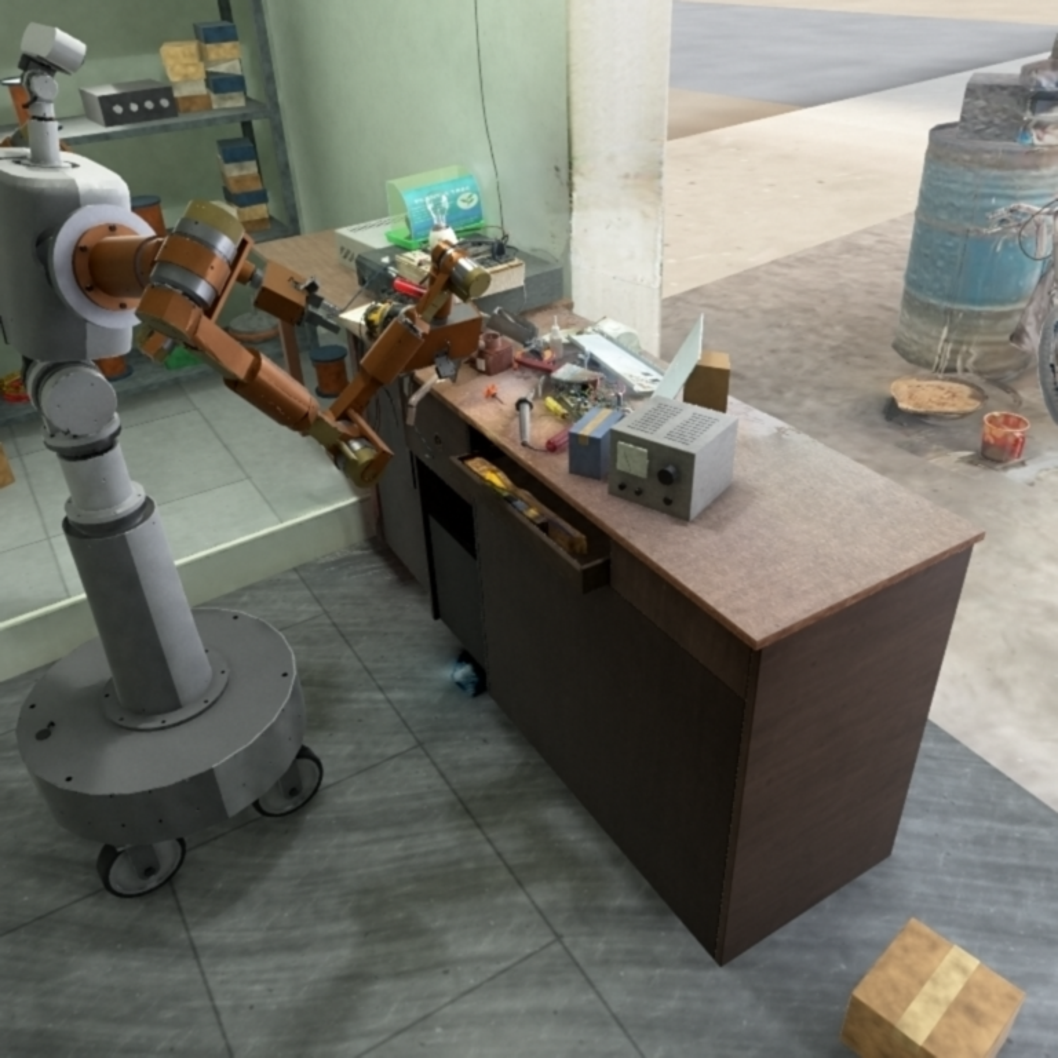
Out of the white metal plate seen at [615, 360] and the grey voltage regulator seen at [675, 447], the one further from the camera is the white metal plate.
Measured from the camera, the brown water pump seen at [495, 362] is 7 feet away.
